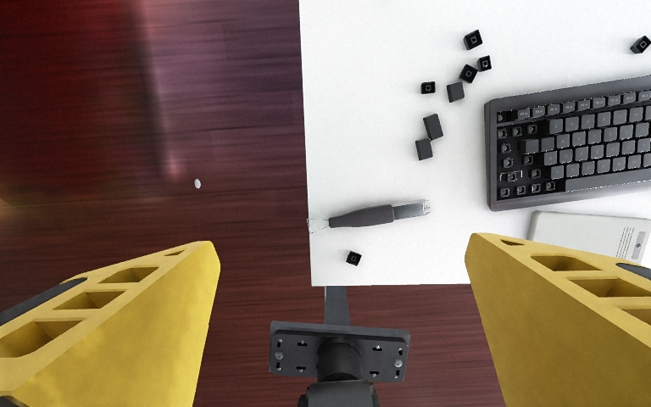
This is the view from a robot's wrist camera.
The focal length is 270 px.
Operator: what's the real distance the removed black keycap located at 436,132 to the dark handled utensil located at 362,217
Round it.
Robot: 6 inches
Operator: Which object lies further away from the lens, the dark handled utensil located at 362,217 or pixel 513,281?
Robot: The dark handled utensil located at 362,217
Operator: Need depth of the removed black keycap located at 436,132 from the camera. Round it.
Robot: 13 inches
Operator: depth from camera for pixel 290,41
Round it.
Robot: 39 inches
Operator: Depth to pixel 560,41, please. Round it.
Robot: 13 inches
Operator: From the camera, how far is pixel 436,79? Round it.
Robot: 13 inches
Operator: For my depth test, please say which of pixel 521,58 and pixel 414,293 is the farther object.
Robot: Pixel 414,293
